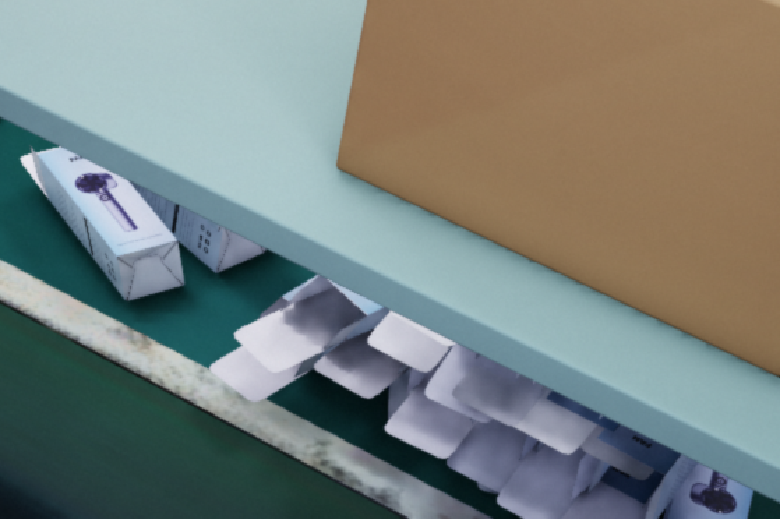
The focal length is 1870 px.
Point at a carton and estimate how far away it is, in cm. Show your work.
Position in the image: (76, 183)
Opposite edges: (77, 236), (136, 192)
Size in the image = √((136 − 77)² + (236 − 192)²) = 74 px
Actual size ≈ 7.0 cm
Depth = focal length × actual size / size in the image = 1870 × 7.0 / 74 = 176.9 cm
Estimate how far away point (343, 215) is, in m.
0.916
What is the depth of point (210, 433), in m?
1.543
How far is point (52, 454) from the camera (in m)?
1.497
